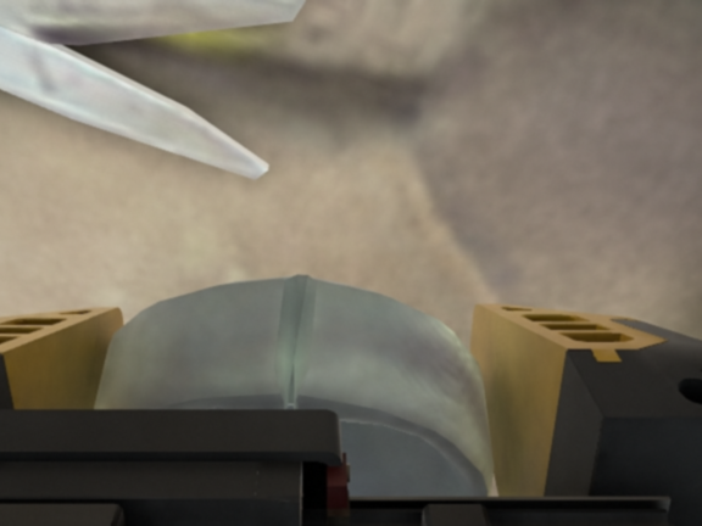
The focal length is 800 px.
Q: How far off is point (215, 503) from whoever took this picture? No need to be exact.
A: ~9 centimetres
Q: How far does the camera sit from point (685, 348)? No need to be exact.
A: ~12 centimetres
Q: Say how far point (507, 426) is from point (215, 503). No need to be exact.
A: ~8 centimetres
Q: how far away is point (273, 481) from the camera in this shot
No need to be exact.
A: ~9 centimetres
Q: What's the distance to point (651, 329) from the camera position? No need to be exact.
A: ~14 centimetres
